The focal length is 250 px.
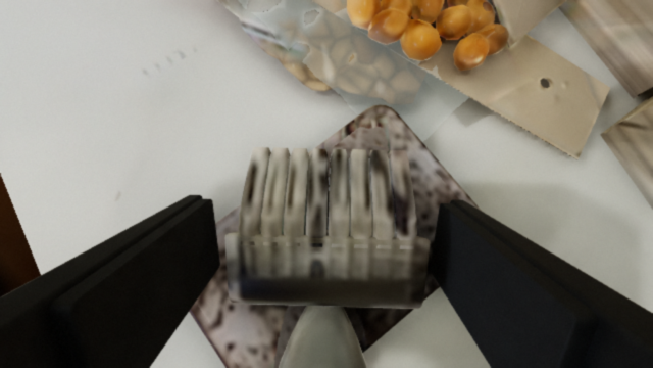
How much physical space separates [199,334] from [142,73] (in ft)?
0.366

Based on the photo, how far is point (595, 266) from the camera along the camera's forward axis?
0.097 metres

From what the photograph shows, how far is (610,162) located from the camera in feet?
0.337

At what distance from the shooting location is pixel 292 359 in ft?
0.205

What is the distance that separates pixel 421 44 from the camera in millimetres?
92

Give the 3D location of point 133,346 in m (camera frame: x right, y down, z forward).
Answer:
(-0.033, 0.028, 0.042)

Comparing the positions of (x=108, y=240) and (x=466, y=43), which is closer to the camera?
(x=108, y=240)

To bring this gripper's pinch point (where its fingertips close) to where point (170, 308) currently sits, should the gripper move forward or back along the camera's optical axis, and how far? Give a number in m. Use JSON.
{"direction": "back", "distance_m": 0.021}

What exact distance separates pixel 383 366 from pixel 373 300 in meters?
0.049

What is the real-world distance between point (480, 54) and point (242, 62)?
9.6 centimetres

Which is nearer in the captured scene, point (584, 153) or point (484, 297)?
point (484, 297)

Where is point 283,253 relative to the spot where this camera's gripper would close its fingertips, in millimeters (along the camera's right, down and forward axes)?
(-10, 2, -13)

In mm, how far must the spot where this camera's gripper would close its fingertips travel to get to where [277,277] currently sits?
19

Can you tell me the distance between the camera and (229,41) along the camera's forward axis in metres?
0.111

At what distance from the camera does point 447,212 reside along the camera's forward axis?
0.066 m

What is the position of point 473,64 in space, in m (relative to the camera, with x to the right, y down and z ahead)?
(0.057, -0.046, 0.095)

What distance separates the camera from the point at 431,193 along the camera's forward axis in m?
0.083

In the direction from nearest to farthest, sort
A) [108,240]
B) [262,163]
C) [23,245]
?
[108,240]
[262,163]
[23,245]

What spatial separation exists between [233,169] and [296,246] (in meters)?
0.057

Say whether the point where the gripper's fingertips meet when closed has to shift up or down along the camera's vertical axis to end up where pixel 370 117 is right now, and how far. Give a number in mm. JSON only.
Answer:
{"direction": "up", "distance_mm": 39}

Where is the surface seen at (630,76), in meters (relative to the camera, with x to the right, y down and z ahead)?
(0.127, -0.045, 0.104)

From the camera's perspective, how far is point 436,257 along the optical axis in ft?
0.236

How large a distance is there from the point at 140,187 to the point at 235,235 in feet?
0.227

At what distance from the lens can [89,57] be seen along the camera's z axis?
0.110 m

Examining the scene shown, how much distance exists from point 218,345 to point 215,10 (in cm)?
13.5

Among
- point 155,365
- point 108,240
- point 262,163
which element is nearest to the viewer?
point 108,240

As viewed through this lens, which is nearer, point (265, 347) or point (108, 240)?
point (108, 240)
